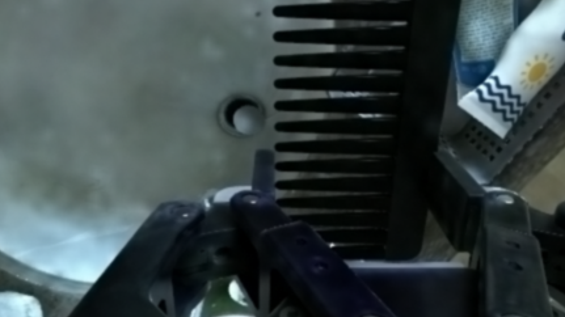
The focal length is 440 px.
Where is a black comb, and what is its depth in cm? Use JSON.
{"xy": [401, 182], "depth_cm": 16.6}
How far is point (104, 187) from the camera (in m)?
0.52
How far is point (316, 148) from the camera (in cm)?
16.1
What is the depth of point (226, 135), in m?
0.54
